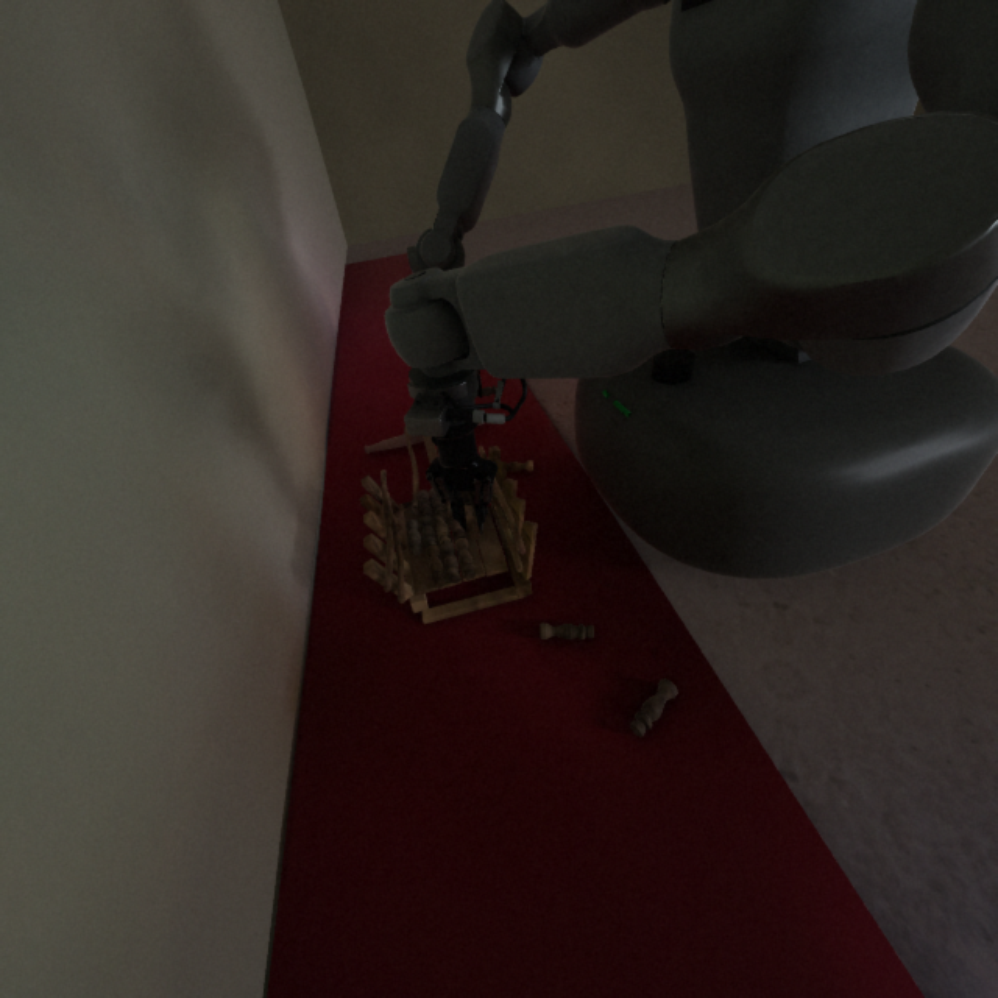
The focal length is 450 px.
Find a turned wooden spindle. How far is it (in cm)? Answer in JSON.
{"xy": [649, 707], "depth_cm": 54.7}
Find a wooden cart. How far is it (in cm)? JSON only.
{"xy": [389, 524], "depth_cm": 72.3}
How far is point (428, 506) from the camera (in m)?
0.818
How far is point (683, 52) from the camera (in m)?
0.474
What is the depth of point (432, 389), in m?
0.470
